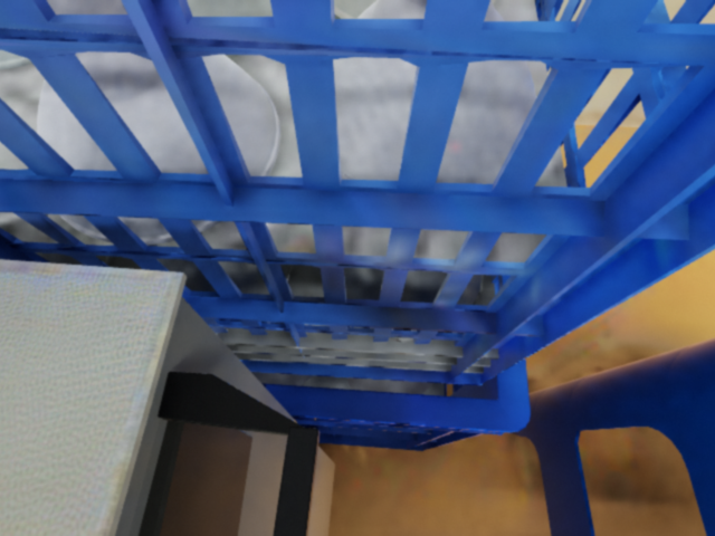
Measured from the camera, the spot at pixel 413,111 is 11 cm away.
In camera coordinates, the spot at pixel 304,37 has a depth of 10 cm.
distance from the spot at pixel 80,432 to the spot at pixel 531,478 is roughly 77 cm
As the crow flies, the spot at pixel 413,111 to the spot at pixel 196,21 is 5 cm.
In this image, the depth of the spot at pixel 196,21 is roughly 10 cm.
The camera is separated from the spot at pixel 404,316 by 25 cm.
